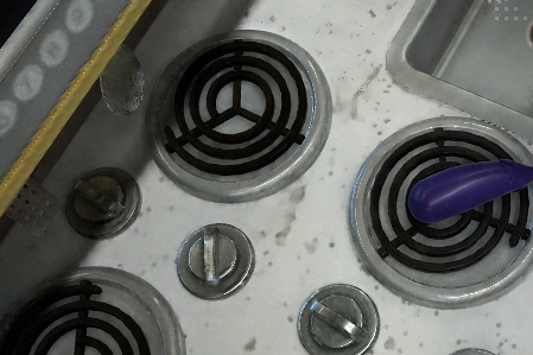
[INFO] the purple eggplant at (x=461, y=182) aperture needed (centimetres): 2.7
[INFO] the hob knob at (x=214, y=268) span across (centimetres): 3.4
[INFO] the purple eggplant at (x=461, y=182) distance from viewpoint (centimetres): 51.1
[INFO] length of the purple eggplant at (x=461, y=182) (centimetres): 7.6
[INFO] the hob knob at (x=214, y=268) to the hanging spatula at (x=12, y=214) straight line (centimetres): 12.5
